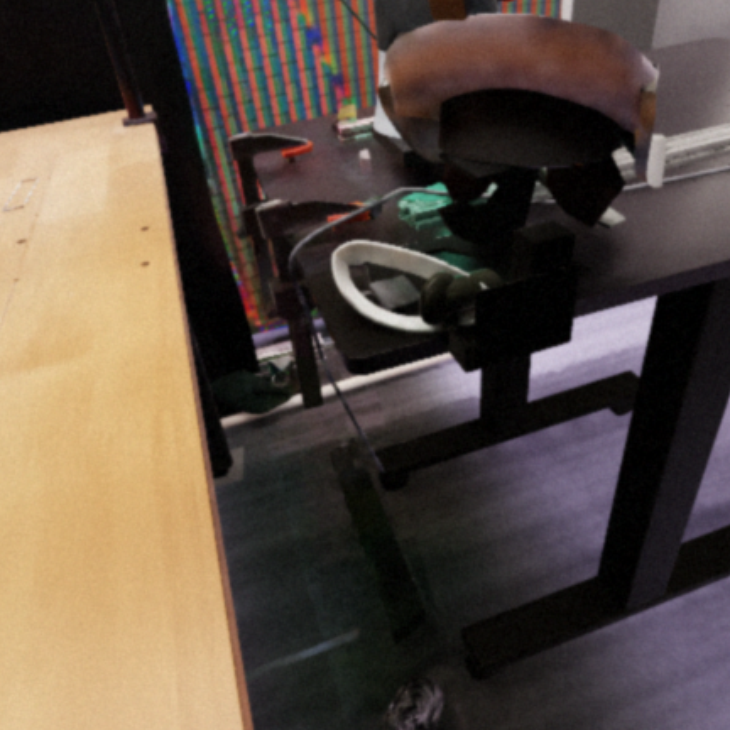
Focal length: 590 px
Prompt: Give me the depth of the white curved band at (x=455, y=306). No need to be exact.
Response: Approximately 41 cm

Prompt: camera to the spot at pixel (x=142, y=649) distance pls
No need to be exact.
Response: Approximately 25 cm

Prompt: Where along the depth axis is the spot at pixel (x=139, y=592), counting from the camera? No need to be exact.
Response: Approximately 27 cm

